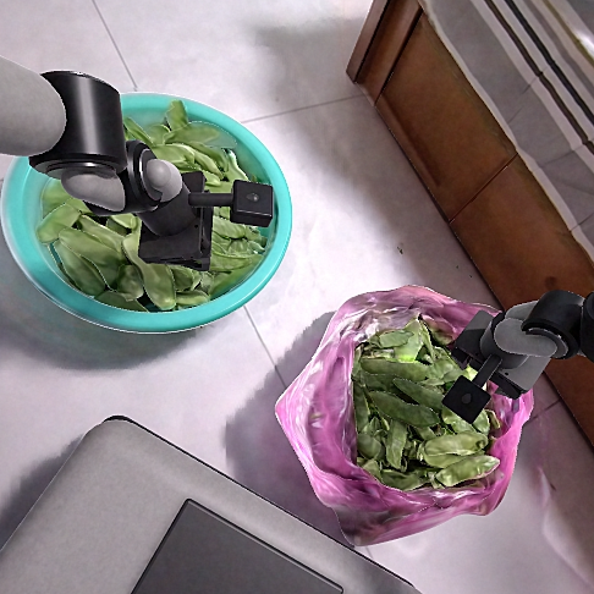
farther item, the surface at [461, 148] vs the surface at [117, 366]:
surface at [461, 148]
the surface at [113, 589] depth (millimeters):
459
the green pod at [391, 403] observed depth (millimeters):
697
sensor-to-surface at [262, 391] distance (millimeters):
767
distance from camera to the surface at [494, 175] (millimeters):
847
